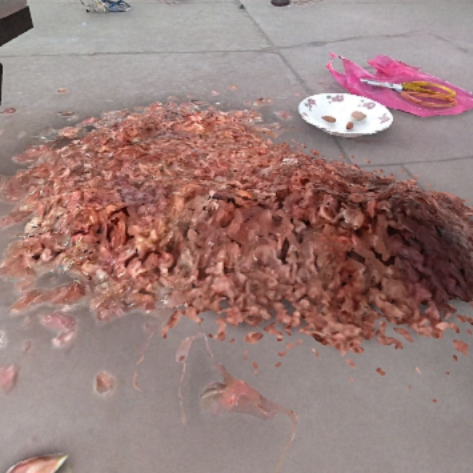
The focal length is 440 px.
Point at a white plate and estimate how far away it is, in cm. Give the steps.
Position in the image: (340, 107)
Edges: (301, 115), (391, 115)
Size in the image = 391 - 301 = 90 px
Real size: about 15.2 cm
Distance = focal length * real size / size in the image = 440 * 15.2 / 90 = 74.3 cm
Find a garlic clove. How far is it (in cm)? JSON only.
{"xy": [40, 464], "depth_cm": 29.2}
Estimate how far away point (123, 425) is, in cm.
32.6
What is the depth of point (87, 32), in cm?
111.6
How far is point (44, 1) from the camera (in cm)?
135.4
